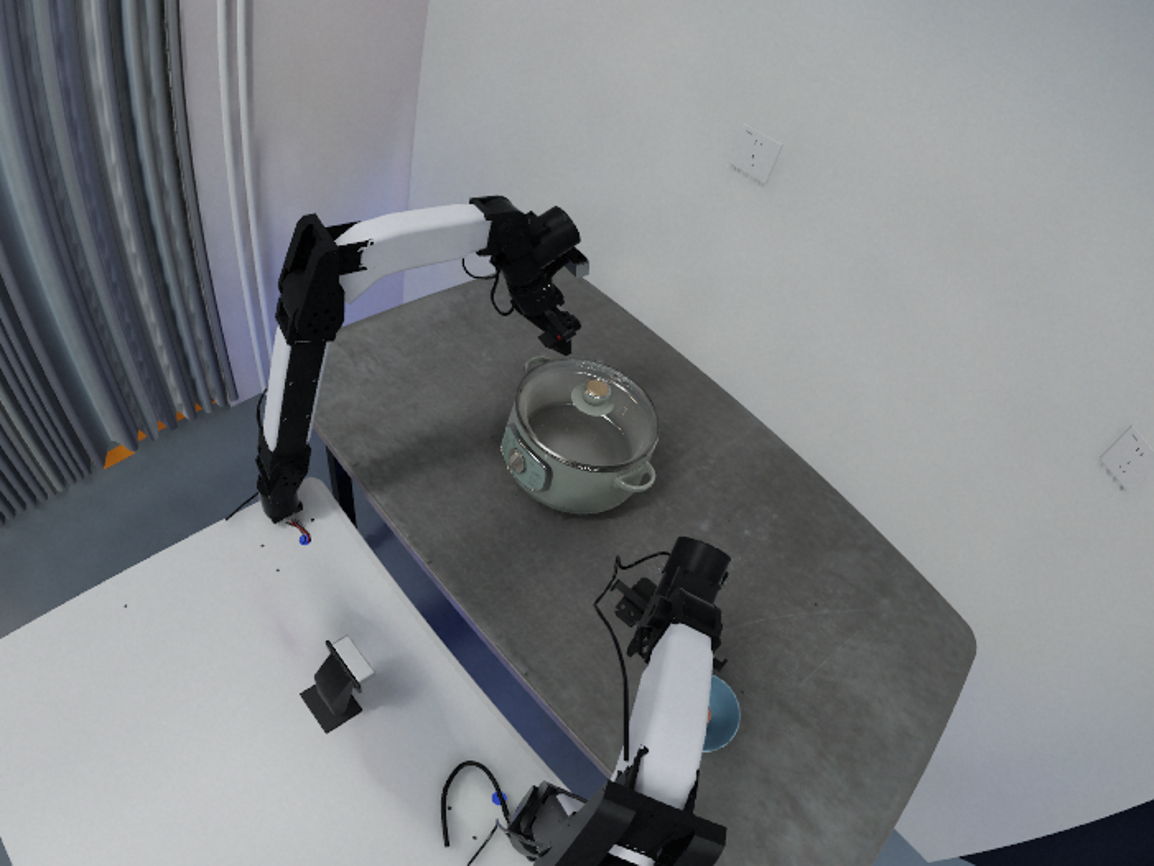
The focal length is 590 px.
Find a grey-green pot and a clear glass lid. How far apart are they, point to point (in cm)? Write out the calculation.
Grey-green pot: pixel (535, 470), depth ≈ 89.7 cm
Clear glass lid: pixel (583, 430), depth ≈ 88.4 cm
Offset in the image plane ≈ 9.3 cm
Depth offset = 89.7 − 88.4 = 1.3 cm
Straight-line distance = √(offset in the image plane² + depth offset²) = √(9.3² + 1.3²) = 9.4 cm
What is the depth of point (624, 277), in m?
1.331
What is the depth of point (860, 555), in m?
1.038
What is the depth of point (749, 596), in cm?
94.0
